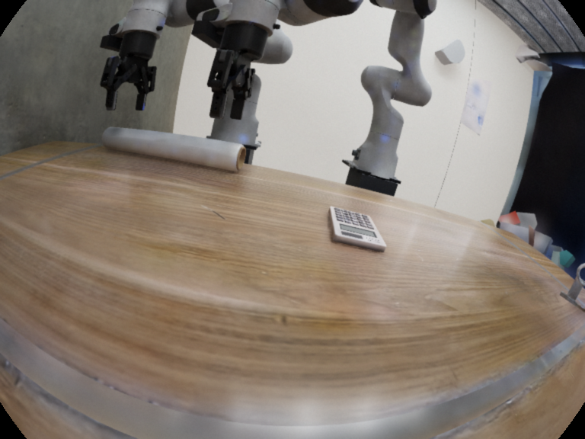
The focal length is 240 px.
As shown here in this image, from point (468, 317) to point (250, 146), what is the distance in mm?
683

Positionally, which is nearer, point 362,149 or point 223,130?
point 223,130

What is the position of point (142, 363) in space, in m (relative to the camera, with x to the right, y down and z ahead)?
(-0.064, 0.061, 0.073)

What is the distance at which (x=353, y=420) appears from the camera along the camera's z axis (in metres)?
0.07

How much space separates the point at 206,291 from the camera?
0.415 ft

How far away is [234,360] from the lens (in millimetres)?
90

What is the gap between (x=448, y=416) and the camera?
69 mm

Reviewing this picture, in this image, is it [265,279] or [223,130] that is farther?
[223,130]

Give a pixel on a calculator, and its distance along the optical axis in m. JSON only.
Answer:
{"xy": [340, 221], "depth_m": 0.256}

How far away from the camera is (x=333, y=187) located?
43.7cm

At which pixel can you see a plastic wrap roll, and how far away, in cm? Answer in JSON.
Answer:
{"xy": [204, 151], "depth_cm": 36.3}

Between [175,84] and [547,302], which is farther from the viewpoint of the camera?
[175,84]

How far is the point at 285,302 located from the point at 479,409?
134 millimetres

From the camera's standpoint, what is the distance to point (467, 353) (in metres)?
0.11

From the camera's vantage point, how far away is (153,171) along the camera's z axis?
305 millimetres

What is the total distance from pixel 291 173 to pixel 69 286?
0.42 metres

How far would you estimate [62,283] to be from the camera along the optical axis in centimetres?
8.8

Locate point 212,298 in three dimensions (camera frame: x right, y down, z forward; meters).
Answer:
(-0.045, 0.044, 0.123)

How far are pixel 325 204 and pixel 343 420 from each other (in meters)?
0.28
